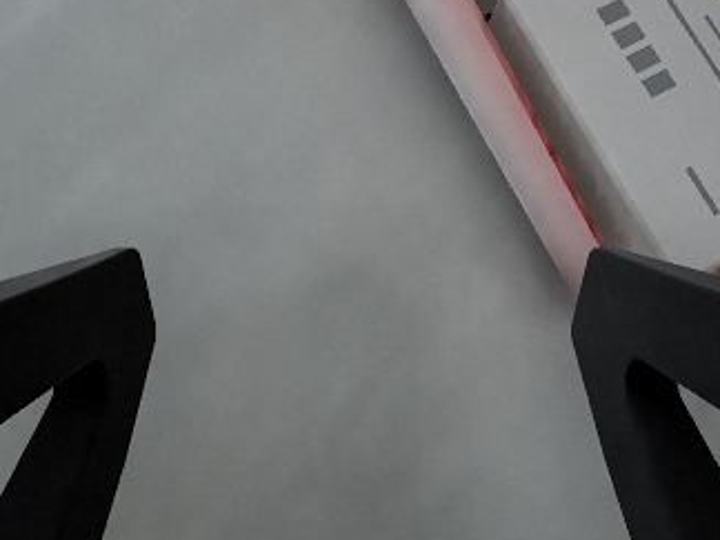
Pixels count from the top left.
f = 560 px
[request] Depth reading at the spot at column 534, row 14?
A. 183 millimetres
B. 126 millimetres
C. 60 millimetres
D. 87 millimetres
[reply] D
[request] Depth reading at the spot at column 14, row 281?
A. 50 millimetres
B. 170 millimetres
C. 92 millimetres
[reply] A
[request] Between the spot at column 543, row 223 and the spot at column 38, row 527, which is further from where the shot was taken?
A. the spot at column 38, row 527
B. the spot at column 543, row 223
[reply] B
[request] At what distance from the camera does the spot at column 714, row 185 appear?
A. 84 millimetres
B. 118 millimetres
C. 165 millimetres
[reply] A
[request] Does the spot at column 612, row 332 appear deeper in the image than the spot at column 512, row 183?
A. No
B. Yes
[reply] A
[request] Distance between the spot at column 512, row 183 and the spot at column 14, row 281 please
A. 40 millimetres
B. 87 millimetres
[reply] B
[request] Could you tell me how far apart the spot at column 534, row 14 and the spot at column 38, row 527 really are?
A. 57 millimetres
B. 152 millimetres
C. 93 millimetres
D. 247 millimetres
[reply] C
